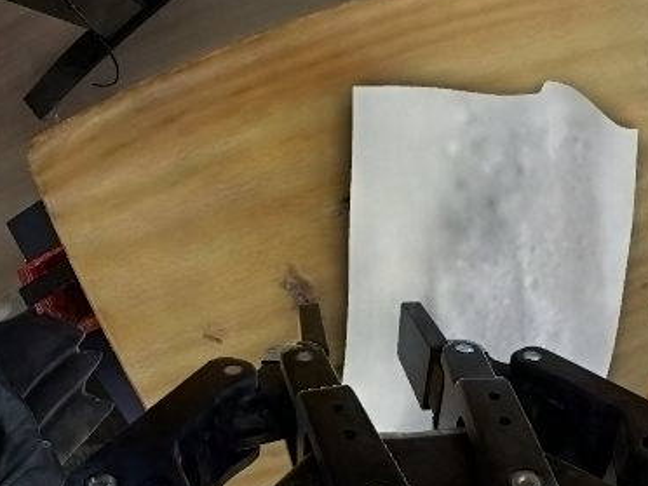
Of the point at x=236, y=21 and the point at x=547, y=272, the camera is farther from the point at x=236, y=21.
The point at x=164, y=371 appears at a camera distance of 19.5 cm.
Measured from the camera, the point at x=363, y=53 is 16.9 cm away.
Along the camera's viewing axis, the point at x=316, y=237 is 18.5 cm out.
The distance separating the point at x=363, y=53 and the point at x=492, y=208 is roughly 7.6 cm.
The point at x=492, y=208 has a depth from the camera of 18.2 cm.
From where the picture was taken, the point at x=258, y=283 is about 18.8 cm away.
